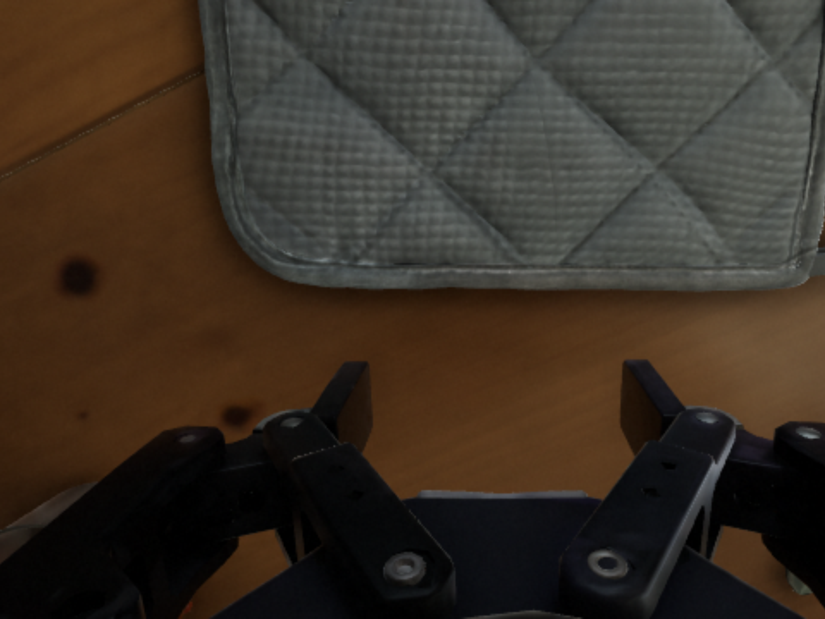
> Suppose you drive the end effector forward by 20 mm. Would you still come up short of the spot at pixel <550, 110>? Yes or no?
yes
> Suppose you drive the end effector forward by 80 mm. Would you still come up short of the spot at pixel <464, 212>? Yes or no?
no
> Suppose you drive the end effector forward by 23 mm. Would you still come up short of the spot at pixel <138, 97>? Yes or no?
yes
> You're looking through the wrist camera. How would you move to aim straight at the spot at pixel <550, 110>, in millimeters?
right by 18 mm, then up by 81 mm
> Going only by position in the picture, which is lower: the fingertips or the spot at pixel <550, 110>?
the fingertips
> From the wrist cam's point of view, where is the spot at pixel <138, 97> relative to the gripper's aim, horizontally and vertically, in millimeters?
left by 125 mm, then up by 86 mm
